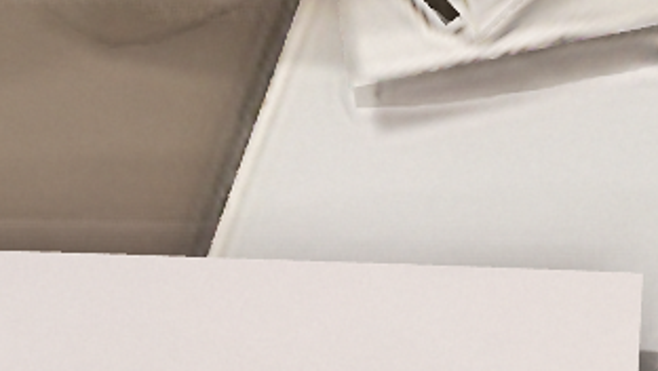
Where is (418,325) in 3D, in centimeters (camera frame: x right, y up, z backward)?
(0.7, -1.1, -12.0)

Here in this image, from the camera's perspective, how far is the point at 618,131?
125 millimetres

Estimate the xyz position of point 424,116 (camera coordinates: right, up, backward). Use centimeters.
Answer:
(0.7, 0.5, -12.3)

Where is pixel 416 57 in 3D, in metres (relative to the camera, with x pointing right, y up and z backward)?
(0.007, 0.010, -0.120)

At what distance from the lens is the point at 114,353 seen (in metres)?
0.12

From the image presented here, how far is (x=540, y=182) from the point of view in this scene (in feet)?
0.41

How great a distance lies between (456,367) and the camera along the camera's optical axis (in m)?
0.12

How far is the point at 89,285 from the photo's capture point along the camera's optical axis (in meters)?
0.12

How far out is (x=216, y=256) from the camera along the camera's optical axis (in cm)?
12.1

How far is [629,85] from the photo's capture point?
0.409 ft

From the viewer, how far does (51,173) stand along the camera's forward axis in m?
0.12

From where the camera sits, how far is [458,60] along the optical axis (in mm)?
121
